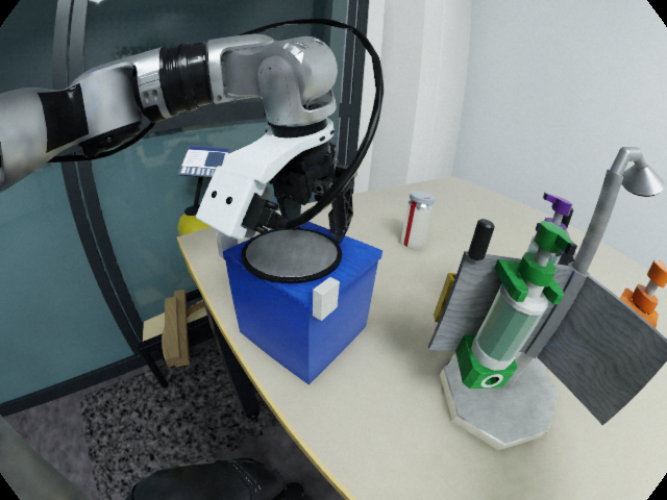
Which of the surface at (146, 343) or the stand at (608, 325) is the shorter distance from the camera? The stand at (608, 325).
farther from camera: the pump bottle at (520, 320) or the crate at (279, 317)? The crate.
Please tell me whether the round disc at (320, 250) or the surface at (65, 382) is farther from the camera. The surface at (65, 382).
